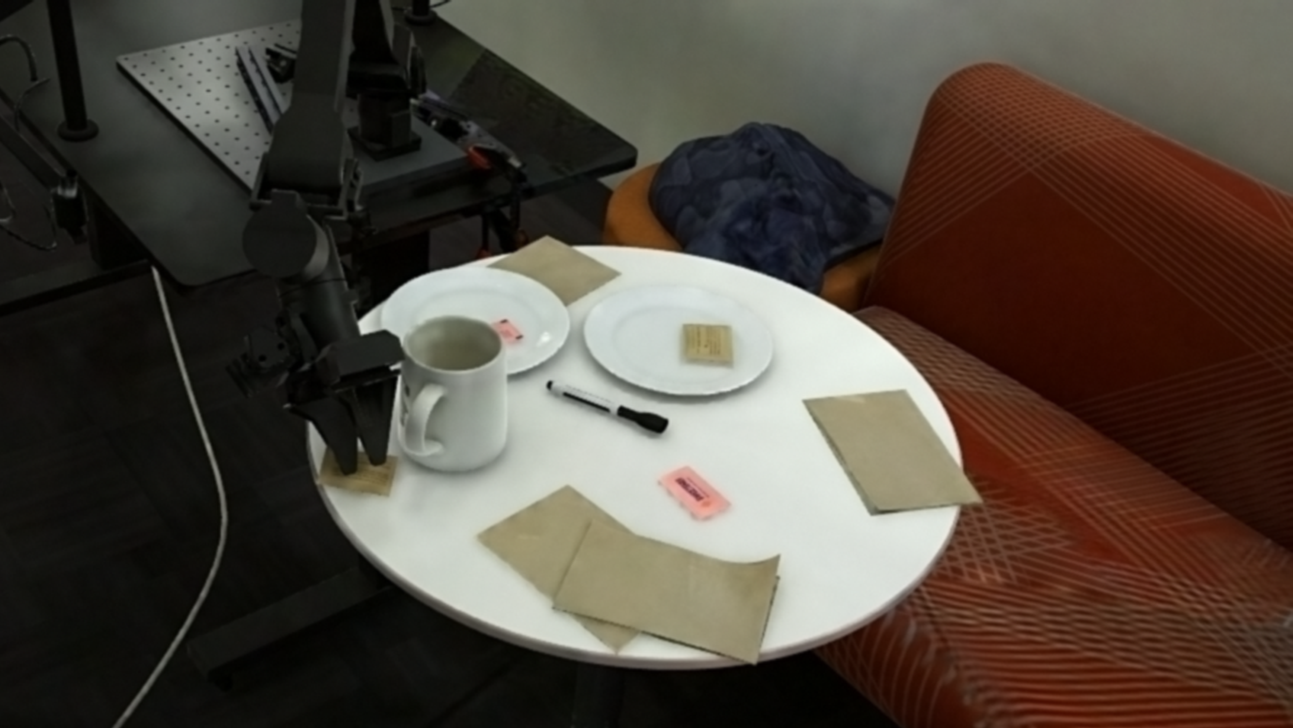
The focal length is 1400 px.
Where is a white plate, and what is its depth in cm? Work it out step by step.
Location: (629, 323)
Endpoints: (584, 328), (771, 351)
Size in pixels = √((771 − 584)² + (351 − 328)²) = 188 px
True size ≈ 18.6 cm
Distance from the camera = focal length × true size ÷ size in pixels = 1400 × 18.6 ÷ 188 = 138.5 cm
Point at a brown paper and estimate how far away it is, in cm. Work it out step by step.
Location: (660, 593)
Endpoints: (575, 557), (771, 610)
Size in pixels = √((771 − 575)² + (610 − 557)²) = 203 px
True size ≈ 16.3 cm
Distance from the camera = focal length × true size ÷ size in pixels = 1400 × 16.3 ÷ 203 = 112.4 cm
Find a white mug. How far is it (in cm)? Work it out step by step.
Location: (455, 433)
Endpoints: (452, 315), (452, 470)
Size in pixels = 470 − 315 = 155 px
True size ≈ 13.6 cm
Distance from the camera = focal length × true size ÷ size in pixels = 1400 × 13.6 ÷ 155 = 122.8 cm
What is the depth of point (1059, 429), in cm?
178.8
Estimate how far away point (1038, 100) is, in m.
1.78
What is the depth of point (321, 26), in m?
1.17
